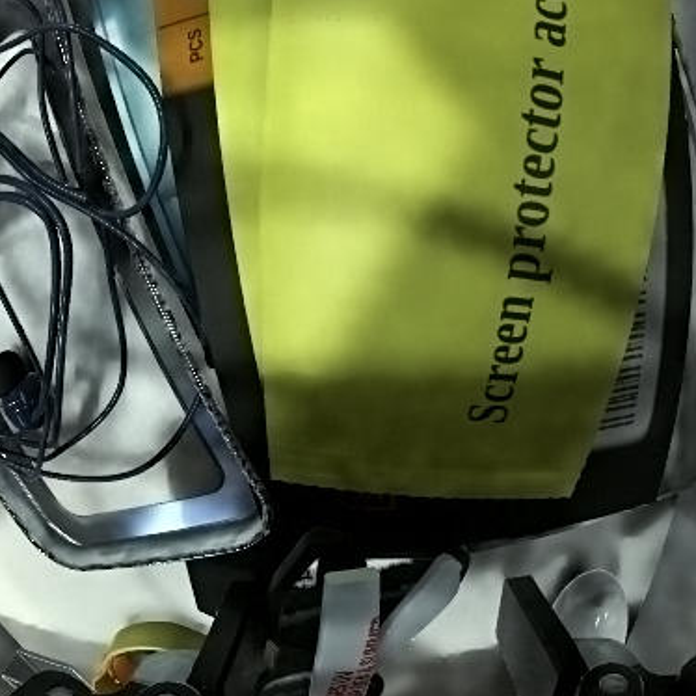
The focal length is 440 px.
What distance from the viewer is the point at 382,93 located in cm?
5.1

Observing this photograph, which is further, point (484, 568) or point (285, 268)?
point (484, 568)

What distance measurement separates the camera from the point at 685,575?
3.73 inches

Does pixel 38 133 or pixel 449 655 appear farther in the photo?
pixel 449 655

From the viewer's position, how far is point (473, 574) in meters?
0.109

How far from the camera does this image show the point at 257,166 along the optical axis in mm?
60

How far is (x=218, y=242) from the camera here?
0.069 m

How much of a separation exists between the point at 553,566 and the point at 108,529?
0.126m

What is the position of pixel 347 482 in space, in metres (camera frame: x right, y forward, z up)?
(0.000, 0.076, -0.024)

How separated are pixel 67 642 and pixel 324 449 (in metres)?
0.182

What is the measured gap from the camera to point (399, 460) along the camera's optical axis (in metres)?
0.073

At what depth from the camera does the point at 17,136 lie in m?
0.070

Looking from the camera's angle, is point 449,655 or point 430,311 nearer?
point 430,311

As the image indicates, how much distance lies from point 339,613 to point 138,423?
5.9 centimetres

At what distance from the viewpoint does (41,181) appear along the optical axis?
6.1 cm

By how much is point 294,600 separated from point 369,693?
8.2 cm

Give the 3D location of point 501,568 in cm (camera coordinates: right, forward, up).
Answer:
(4.2, 10.9, -6.3)

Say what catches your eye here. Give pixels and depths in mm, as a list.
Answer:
- sunglasses [317,609]: 98 mm
- flat yellow sachet [464,56]: 48 mm
- earphones [21,397]: 81 mm
